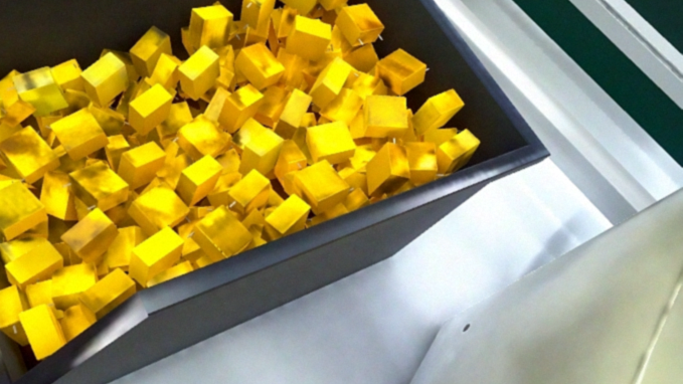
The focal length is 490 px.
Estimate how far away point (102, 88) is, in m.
0.21
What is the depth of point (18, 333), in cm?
17.6
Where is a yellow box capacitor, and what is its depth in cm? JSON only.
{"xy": [149, 52], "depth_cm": 21.6}
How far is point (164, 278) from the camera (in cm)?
17.8
